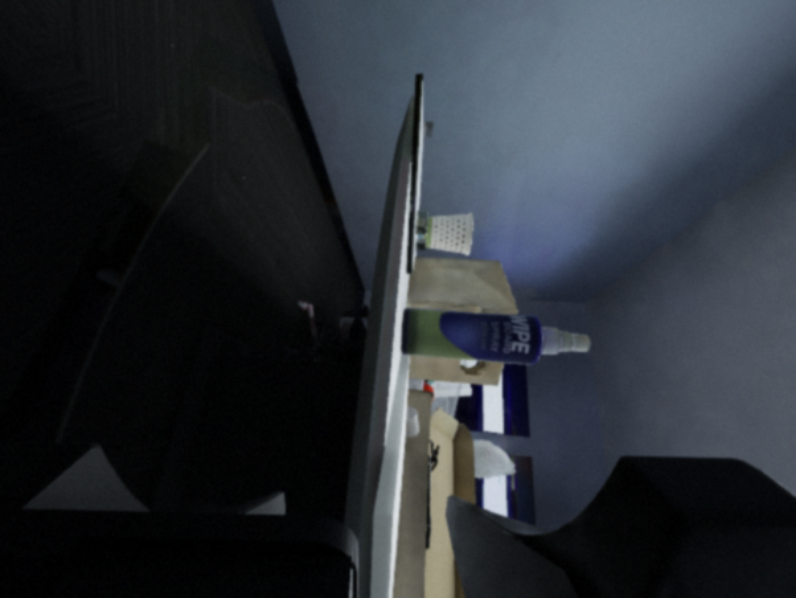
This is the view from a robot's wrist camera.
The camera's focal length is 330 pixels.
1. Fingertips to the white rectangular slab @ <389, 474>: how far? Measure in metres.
0.045 metres.
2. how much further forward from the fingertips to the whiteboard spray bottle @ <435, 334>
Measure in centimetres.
19.9 centimetres.
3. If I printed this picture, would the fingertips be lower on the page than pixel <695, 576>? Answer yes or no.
No.
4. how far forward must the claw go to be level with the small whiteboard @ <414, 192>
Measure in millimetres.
263 millimetres.
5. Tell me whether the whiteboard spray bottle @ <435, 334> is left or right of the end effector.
Right.
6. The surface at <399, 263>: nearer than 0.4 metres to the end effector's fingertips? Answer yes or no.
Yes.
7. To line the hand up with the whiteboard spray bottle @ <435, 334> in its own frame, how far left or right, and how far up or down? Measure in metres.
Right: 0.064 metres, down: 0.014 metres.
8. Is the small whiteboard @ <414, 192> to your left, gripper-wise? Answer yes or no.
No.
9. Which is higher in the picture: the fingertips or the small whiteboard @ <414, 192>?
The small whiteboard @ <414, 192>.
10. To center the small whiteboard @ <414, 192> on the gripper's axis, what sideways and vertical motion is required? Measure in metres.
Right: 0.044 metres, up: 0.120 metres.
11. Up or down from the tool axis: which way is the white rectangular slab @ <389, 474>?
Down.
